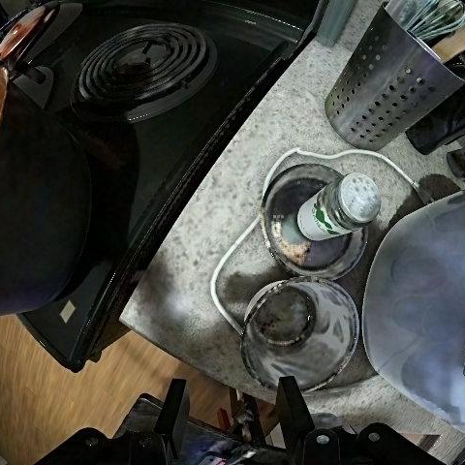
Looking at this frame, how far are the fingertips from the small metal bowl located at (278, 344)?
1: 43 millimetres
2: 83 millimetres
3: 159 millimetres
3: 159 millimetres
What side-to-side motion aligns the claw with the small spice jar located at (324, 204)?
1: 76 millimetres left
2: 76 millimetres right
2: 76 millimetres right
Which way, and how far, should the hand shift sideways to be centered on the surface at (113, 196)?
1: 127 millimetres left
2: 127 millimetres right
1: 127 millimetres left
Give the horizontal offset in the image from the fingertips to the steel utensil holder located at (365, 98).
1: 153 millimetres left
2: 153 millimetres right
2: 153 millimetres right
how far till the fingertips are even with the cooker located at (423, 286)
1: 42 millimetres
2: 87 millimetres
3: 20 millimetres
4: 10 millimetres
1: 42 millimetres
from the fingertips, is the surface at (387, 328) under 90 millimetres away
1: Yes
2: No
2: No
